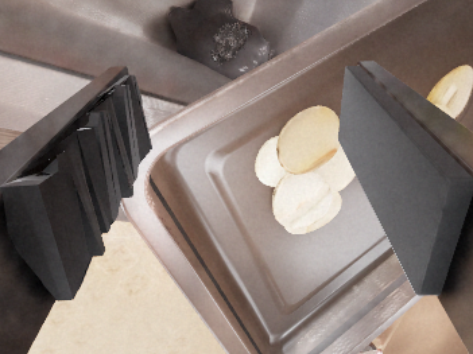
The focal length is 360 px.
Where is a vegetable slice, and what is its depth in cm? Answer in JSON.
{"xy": [303, 197], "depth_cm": 23.4}
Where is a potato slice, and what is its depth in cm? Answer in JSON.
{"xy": [458, 84], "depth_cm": 27.7}
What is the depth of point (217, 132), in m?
0.20
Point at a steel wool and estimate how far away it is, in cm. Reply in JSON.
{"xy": [232, 39], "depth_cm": 38.2}
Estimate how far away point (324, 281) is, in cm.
28.9
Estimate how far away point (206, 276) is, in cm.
19.6
